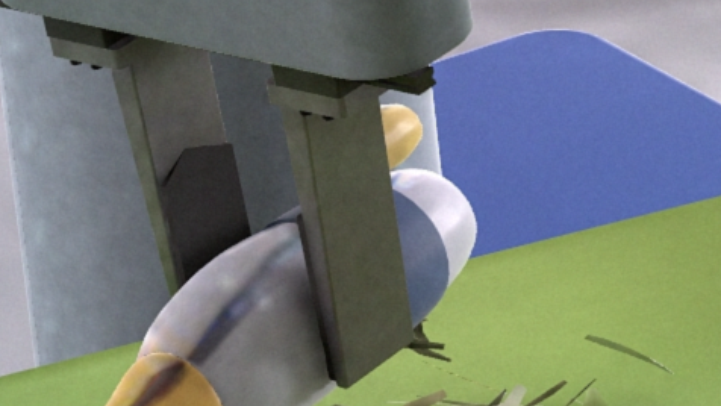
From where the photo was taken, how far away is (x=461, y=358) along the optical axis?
137.0 cm

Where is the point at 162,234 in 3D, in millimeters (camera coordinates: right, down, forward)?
(-55, 9, 1212)

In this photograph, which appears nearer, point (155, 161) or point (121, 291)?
point (155, 161)

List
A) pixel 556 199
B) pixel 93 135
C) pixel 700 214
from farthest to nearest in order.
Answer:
pixel 556 199
pixel 93 135
pixel 700 214

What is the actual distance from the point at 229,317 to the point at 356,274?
36 millimetres

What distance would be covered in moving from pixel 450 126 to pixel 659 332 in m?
0.89

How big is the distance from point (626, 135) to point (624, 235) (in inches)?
31.34

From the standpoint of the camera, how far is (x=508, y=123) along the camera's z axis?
2.26 m

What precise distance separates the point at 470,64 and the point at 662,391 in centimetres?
100.4

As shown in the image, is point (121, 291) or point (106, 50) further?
point (121, 291)

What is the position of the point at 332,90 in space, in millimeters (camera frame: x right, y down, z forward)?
(-7, -29, 1130)

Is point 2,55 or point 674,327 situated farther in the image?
point 2,55

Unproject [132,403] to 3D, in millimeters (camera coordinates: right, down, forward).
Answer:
(-61, 54, 1168)

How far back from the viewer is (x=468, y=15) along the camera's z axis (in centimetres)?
112.9

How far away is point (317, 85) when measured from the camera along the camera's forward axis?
113.4 cm

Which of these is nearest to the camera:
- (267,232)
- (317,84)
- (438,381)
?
(317,84)

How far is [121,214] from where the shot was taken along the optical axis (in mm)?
1593

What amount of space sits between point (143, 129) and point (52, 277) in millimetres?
442

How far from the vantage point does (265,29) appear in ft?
3.71

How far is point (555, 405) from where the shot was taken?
133.6 centimetres

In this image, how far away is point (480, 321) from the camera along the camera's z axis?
1.39 metres

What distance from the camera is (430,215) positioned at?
1.23 meters
